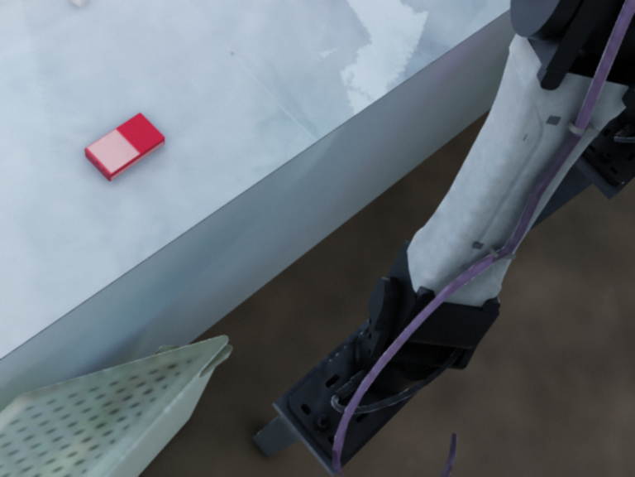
### open gripper how much for the staple box at (123, 156) in m?
approximately 0.038 m

